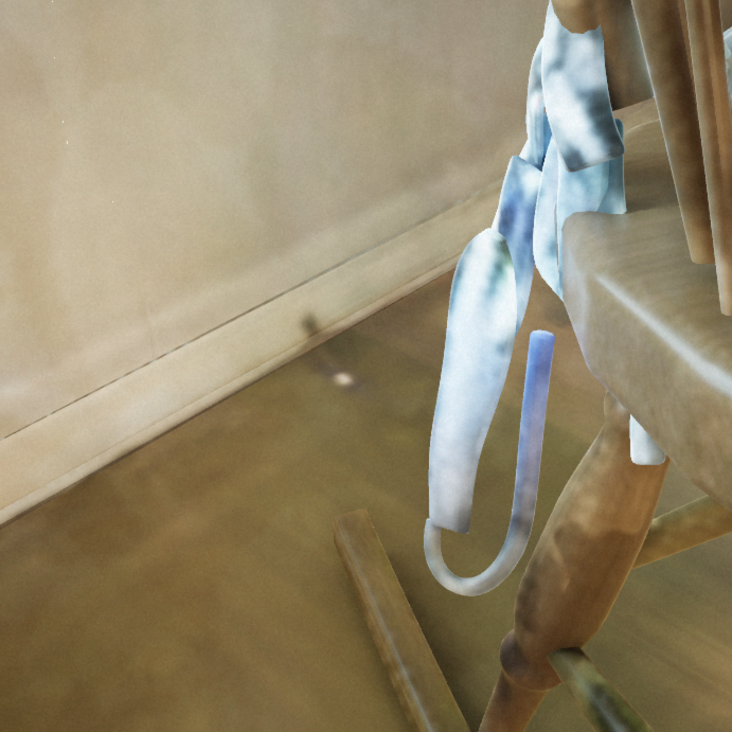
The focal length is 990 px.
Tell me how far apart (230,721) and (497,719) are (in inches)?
6.91

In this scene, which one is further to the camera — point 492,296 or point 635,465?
point 635,465

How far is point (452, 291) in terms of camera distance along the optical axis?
320 mm

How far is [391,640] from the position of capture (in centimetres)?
58.0

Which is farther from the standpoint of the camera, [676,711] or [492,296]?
[676,711]

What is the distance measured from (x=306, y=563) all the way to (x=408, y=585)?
0.246ft

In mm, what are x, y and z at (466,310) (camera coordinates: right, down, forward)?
(32, -18, 316)

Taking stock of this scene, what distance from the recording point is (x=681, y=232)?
270mm

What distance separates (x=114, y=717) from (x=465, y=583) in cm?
34.6

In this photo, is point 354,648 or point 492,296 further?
point 354,648

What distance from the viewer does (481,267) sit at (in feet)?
1.013

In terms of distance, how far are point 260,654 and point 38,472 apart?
252mm

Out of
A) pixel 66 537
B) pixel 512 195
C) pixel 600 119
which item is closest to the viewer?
pixel 600 119

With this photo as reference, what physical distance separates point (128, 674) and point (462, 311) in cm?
41.3

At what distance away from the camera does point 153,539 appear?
0.724 meters

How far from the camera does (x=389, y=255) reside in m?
0.958

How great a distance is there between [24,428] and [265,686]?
28.4cm

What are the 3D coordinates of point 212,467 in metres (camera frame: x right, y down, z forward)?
(-0.122, 0.081, 0.787)

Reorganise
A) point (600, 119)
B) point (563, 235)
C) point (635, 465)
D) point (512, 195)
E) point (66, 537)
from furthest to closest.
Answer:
1. point (66, 537)
2. point (635, 465)
3. point (512, 195)
4. point (563, 235)
5. point (600, 119)

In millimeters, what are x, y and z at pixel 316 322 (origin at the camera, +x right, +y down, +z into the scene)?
(-46, -40, 920)

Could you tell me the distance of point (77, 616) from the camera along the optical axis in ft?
2.193

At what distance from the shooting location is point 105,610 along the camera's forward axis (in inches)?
26.39

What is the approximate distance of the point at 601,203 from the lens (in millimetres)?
293
